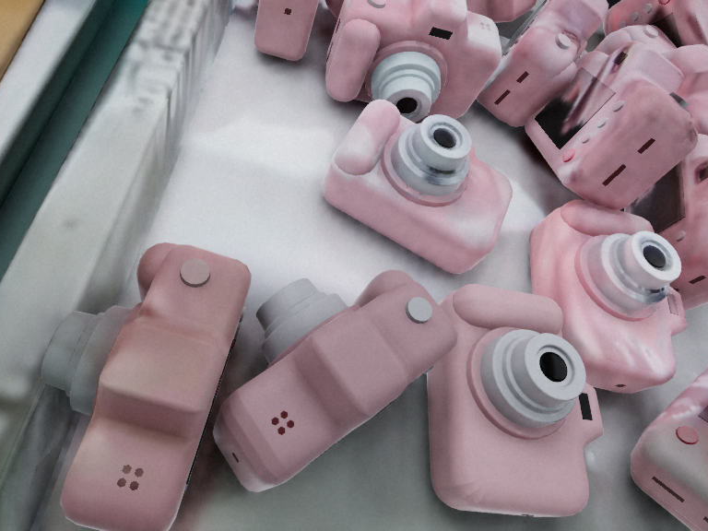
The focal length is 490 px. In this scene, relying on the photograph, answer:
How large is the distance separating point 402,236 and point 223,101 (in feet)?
0.370

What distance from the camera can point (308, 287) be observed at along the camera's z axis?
0.171 metres

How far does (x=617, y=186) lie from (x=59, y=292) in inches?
9.05

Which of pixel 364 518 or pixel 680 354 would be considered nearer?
pixel 364 518

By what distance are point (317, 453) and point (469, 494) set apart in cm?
6.3

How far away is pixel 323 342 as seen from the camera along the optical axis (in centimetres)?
13.5

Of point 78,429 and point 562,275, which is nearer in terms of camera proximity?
point 78,429

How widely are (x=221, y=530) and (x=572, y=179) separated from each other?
20.2 cm

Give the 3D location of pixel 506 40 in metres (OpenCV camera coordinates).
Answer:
(0.102, -0.152, 0.341)

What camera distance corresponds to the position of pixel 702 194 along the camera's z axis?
0.239 meters

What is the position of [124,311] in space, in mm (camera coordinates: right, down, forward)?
(-71, 14, 147)

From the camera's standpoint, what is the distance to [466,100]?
0.268 m

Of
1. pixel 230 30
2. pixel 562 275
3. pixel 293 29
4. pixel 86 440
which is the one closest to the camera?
pixel 86 440

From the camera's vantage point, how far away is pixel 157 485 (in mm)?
116

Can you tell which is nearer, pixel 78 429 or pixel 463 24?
pixel 78 429

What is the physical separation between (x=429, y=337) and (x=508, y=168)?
160 mm

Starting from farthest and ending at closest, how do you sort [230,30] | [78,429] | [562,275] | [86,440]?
[230,30]
[562,275]
[78,429]
[86,440]

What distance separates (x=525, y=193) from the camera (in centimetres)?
27.9

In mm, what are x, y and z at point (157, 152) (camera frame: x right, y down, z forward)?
(-84, -48, 205)

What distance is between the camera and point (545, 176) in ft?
0.951

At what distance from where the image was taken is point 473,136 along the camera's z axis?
28.7cm

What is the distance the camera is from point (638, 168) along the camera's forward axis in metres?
0.222

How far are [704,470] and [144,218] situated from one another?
0.752 feet
